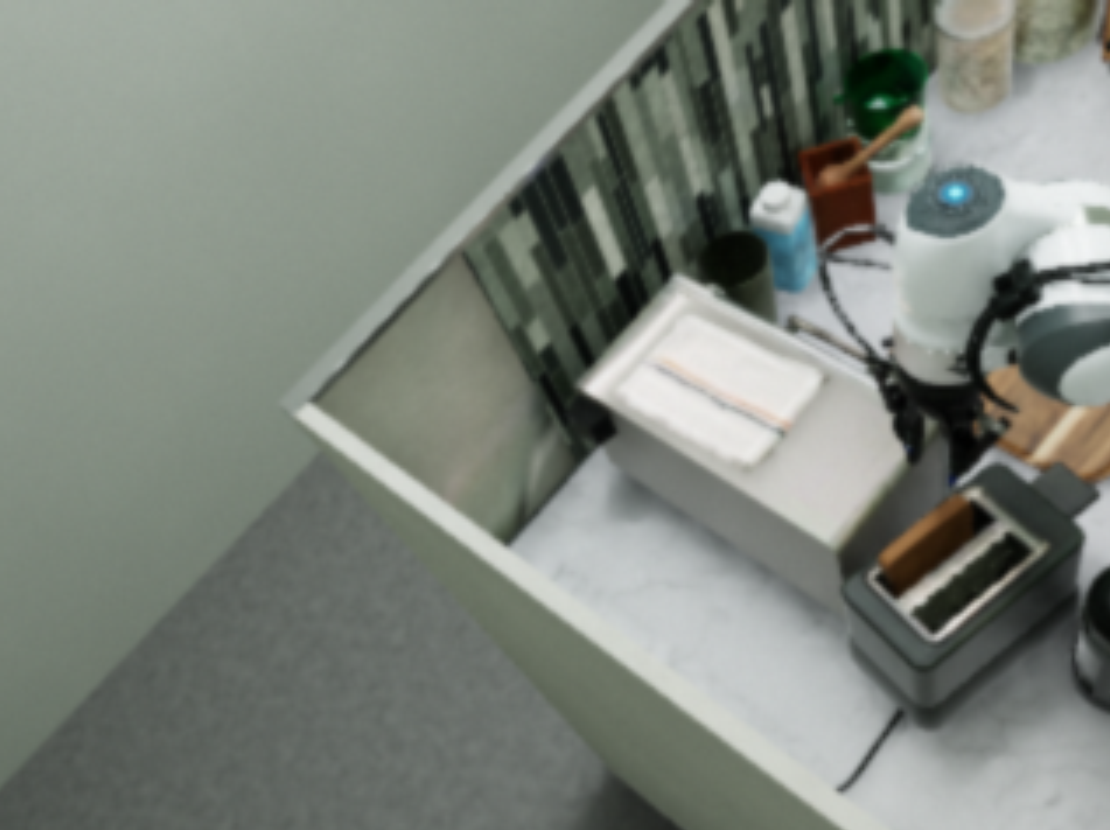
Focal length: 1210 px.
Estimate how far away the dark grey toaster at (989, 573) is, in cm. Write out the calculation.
Physical size ≈ 31.1 cm
Edges: (868, 675), (1094, 487)
Apparent size = √((1094 - 868)² + (675 - 487)²) = 294 px
Depth = focal length · physical size / apparent size = 1210 · 31.1 / 294 = 128.0 cm
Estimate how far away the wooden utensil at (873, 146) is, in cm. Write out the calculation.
Physical size ≈ 17.4 cm
Edges: (816, 188), (922, 112)
Apparent size = √((922 - 816)² + (188 - 112)²) = 130 px
Depth = focal length · physical size / apparent size = 1210 · 17.4 / 130 = 162.0 cm
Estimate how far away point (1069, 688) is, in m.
1.332
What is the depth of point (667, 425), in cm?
137.9
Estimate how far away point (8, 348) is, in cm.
219.3
